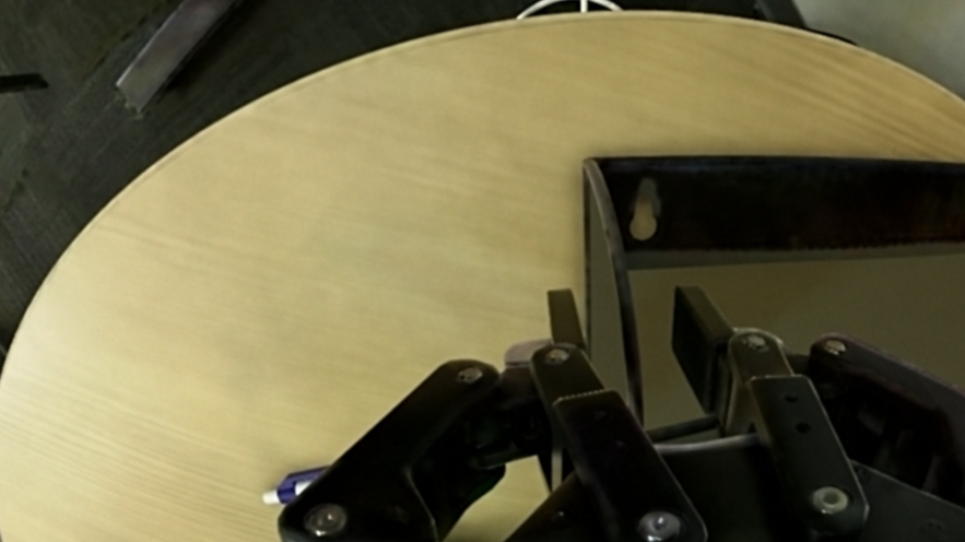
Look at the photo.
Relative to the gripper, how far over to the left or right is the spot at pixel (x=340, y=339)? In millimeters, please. 102mm left
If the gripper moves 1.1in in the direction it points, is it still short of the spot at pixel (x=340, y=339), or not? Yes
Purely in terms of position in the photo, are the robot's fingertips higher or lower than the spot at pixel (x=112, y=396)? Higher
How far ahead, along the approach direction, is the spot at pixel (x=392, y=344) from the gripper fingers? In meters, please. Roughly 0.061m
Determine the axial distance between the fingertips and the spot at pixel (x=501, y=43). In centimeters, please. Roughly 6.3cm
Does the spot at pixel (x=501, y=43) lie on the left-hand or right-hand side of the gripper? Left
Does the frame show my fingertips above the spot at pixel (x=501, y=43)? No
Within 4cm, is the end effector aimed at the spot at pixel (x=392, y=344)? No
